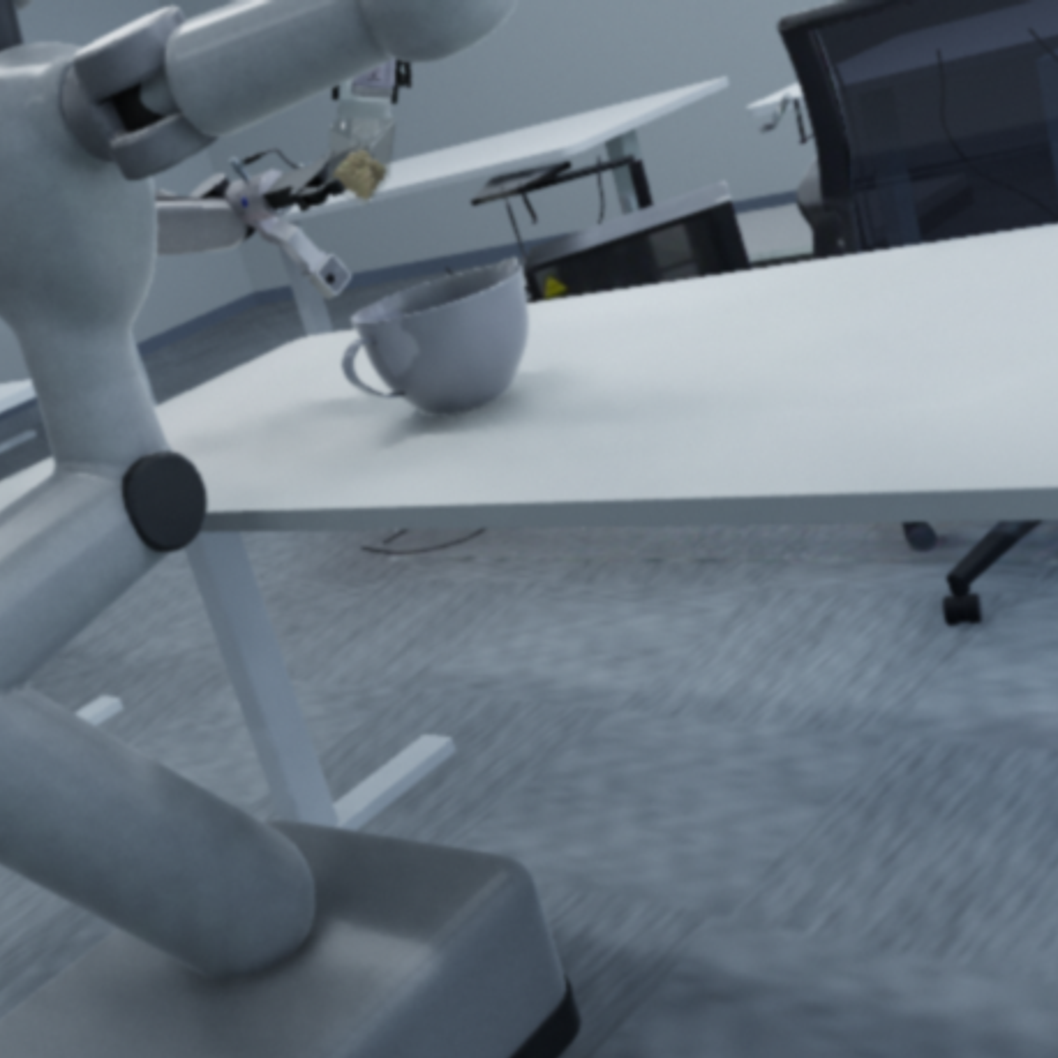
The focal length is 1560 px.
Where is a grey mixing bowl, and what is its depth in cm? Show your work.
Location: (483, 310)
Edges: (344, 376), (528, 323)
Apparent size = √((528 − 344)² + (376 − 323)²) = 191 px
True size ≈ 21.8 cm
Distance = focal length × true size ÷ apparent size = 1560 × 21.8 ÷ 191 = 178.1 cm
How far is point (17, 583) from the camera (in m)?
1.495
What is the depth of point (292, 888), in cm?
171.2
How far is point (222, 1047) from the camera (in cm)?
160.2
